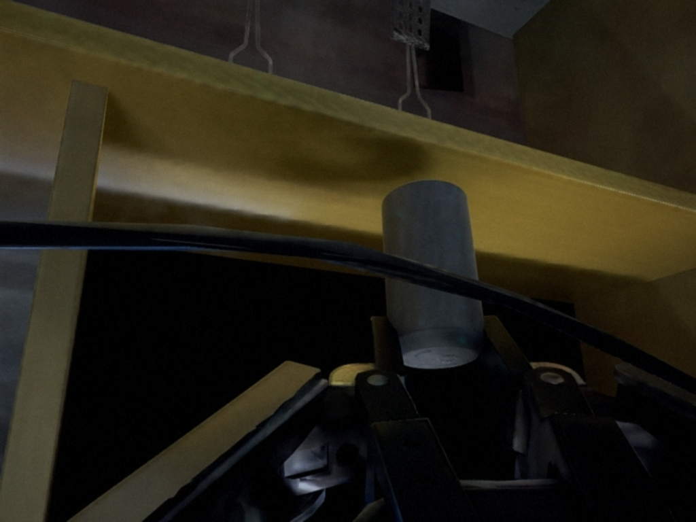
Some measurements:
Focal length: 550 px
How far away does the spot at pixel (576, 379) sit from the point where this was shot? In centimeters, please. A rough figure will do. 13
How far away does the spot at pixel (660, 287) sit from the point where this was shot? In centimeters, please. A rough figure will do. 32
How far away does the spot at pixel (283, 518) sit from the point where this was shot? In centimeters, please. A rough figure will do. 11
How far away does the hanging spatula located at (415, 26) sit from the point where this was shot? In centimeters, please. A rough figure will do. 35
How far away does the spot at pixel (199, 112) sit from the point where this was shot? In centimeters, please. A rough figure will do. 16
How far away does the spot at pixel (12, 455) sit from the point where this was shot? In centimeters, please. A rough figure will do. 11
